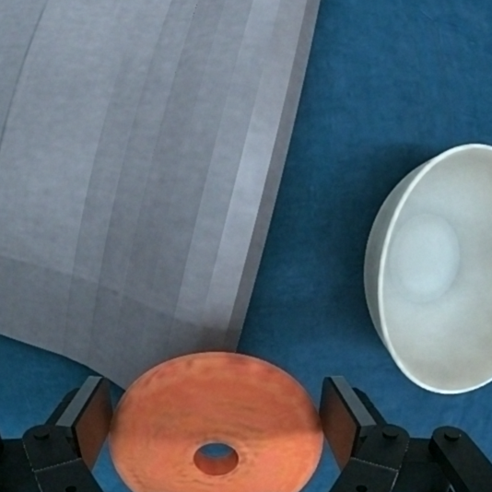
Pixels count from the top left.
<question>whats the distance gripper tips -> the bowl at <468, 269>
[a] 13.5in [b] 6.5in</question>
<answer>[b] 6.5in</answer>
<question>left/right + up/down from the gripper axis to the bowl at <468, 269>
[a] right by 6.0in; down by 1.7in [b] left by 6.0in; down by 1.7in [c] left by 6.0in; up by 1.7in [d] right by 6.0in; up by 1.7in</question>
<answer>[d] right by 6.0in; up by 1.7in</answer>
